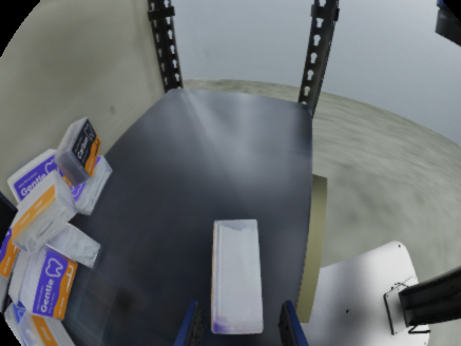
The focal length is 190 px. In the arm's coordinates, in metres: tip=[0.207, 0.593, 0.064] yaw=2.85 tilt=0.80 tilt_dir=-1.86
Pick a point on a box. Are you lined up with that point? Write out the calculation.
Box: at (42, 222)
Going straight down, the gripper lands at: (241, 313)
Gap right in the picture ≈ -0.194 m
Gap up in the picture ≈ 0.042 m
Picture right, in the arm's axes = (cos(yaw), sin(yaw)) = (cos(2.85), sin(2.85)) = (-0.958, 0.287)
Picture up, in the arm's axes = (-sin(yaw), cos(yaw)) = (-0.287, -0.958)
Move = gap right · picture right + gap up · picture up = -0.194 · (-0.958, 0.287) + 0.042 · (-0.287, -0.958) = (0.174, -0.096) m
New position = tip + move = (0.207, 0.593) + (0.174, -0.096) = (0.381, 0.497) m
Distance to move = √(0.174² + (-0.096)²) = 0.199 m
Lined up (within 0.02 m)? 0.199 ≥ 0.02, so no
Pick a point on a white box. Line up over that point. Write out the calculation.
White box: at (236, 263)
Going straight down, the gripper lands at: (241, 313)
Gap right in the picture ≈ -0.003 m
Gap up in the picture ≈ 0.038 m
Picture right, in the arm's axes = (cos(yaw), sin(yaw)) = (cos(2.85), sin(2.85)) = (-0.958, 0.287)
Picture up, in the arm's axes = (-sin(yaw), cos(yaw)) = (-0.287, -0.958)
Move = gap right · picture right + gap up · picture up = -0.003 · (-0.958, 0.287) + 0.038 · (-0.287, -0.958) = (-0.008, -0.037) m
New position = tip + move = (0.207, 0.593) + (-0.008, -0.037) = (0.199, 0.556) m
Distance to move = √((-0.008)² + (-0.037)²) = 0.038 m
Lined up before moving (within 0.02 m)? 0.038 ≥ 0.02, so no
